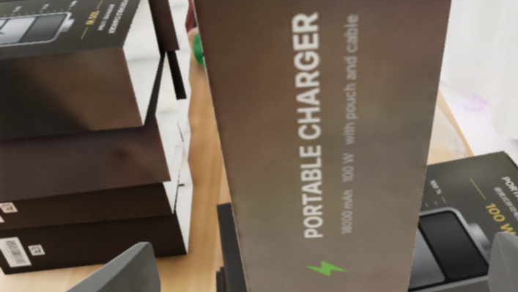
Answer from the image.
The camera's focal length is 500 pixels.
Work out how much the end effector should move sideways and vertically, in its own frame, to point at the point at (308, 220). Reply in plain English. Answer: It's 0.002 m left and 0.025 m down in the gripper's frame.
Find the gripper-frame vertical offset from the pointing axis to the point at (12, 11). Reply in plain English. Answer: For the arm to point straight at the point at (12, 11), its up/down shift in the gripper's frame is 0.016 m down.
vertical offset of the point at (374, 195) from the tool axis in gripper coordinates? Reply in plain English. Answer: For the arm to point straight at the point at (374, 195), its up/down shift in the gripper's frame is 0.014 m down.
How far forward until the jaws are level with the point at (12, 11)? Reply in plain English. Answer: 0.287 m.
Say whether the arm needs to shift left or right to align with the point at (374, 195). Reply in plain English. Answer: That's right.
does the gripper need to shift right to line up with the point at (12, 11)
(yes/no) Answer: no
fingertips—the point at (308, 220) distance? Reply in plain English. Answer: Distance is 0.053 m.
